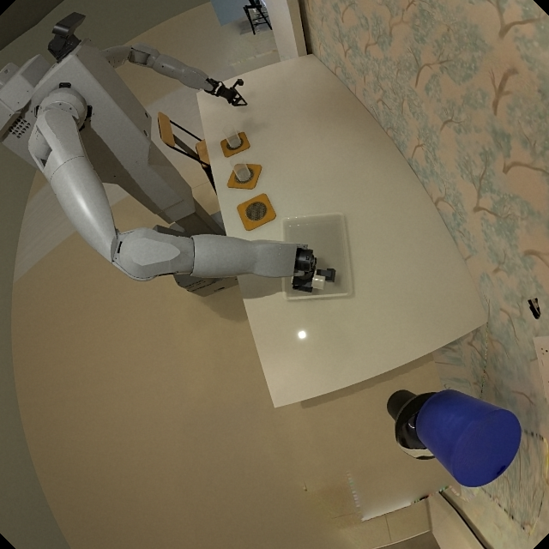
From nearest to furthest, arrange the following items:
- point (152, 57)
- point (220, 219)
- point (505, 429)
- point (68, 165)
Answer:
point (68, 165) < point (505, 429) < point (152, 57) < point (220, 219)

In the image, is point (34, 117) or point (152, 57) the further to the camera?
point (152, 57)

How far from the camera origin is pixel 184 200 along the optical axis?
1.073 metres

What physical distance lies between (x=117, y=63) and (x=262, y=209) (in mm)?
938

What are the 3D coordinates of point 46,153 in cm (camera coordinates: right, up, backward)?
(-55.6, 29.4, -41.2)

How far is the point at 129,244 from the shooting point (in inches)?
19.01

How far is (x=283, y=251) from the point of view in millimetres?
667

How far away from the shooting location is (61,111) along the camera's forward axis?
400mm

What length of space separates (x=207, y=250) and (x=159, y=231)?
92.9cm

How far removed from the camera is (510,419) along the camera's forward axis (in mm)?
444

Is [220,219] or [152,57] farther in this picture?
[220,219]

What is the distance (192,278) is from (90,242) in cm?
107.9

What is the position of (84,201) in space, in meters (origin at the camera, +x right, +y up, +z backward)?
(-0.401, 0.155, -0.431)

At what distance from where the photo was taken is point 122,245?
0.488 meters

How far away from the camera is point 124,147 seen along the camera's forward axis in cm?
68.5

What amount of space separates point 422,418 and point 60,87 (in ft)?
5.316

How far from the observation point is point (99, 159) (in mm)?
682
